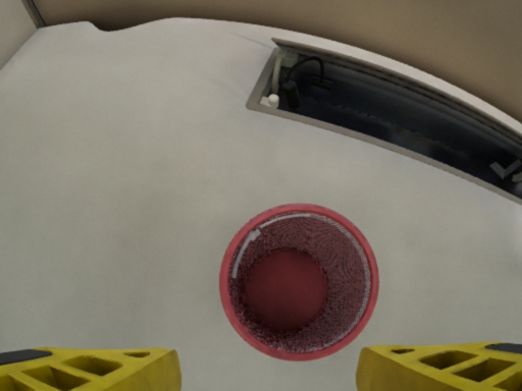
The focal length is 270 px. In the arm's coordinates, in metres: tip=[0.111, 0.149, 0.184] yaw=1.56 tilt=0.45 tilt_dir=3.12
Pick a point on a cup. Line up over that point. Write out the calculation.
Cup: pixel (267, 283)
Going straight down, the gripper lands at: (263, 327)
Offset right in the image ≈ 0.005 m
Offset up in the image ≈ 0.038 m
Image right, in the arm's axes = (cos(yaw), sin(yaw)) = (cos(1.56), sin(1.56)) = (0.011, 1.000)
Image up, in the arm's axes = (-sin(yaw), cos(yaw)) = (-1.000, 0.011)
Move = offset right · image right + offset up · image up = 0.005 · (0.011, 1.000) + 0.038 · (-1.000, 0.011) = (-0.038, 0.005) m
Target = tip + move = (0.111, 0.149) + (-0.038, 0.005) = (0.073, 0.154) m
Distance to move = √((-0.038)² + 0.005²) = 0.038 m
Lined up before moving (within 0.02 m)? 0.038 ≥ 0.02, so no
